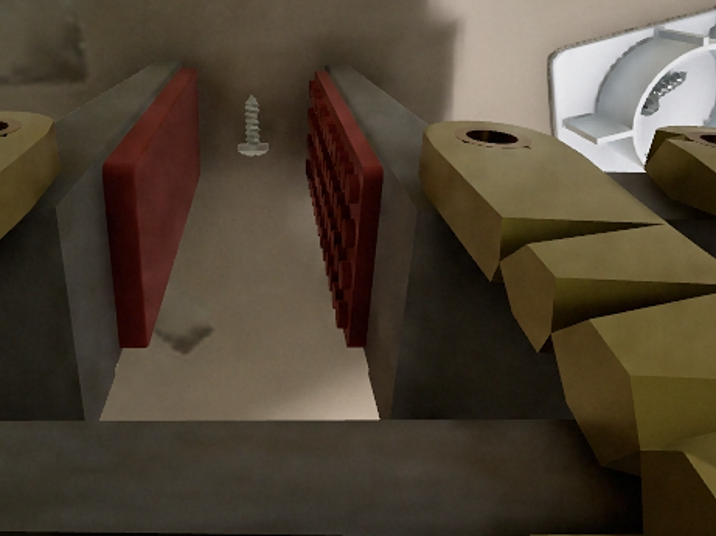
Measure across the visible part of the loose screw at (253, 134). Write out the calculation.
Physical size: about 1.1 cm
Endpoints: (253, 97), (253, 155)
Size in pixels = 155 - 97 = 58 px
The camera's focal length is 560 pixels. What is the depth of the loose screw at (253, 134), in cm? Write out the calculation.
Distance from the camera = focal length * physical size / size in pixels = 560 * 1.1 / 58 = 10.6 cm
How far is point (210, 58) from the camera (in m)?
0.106
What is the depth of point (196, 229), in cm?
12.0
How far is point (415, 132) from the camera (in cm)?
6.3
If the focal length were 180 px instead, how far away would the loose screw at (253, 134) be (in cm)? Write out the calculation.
Distance from the camera = focal length * physical size / size in pixels = 180 * 1.1 / 58 = 3.4 cm
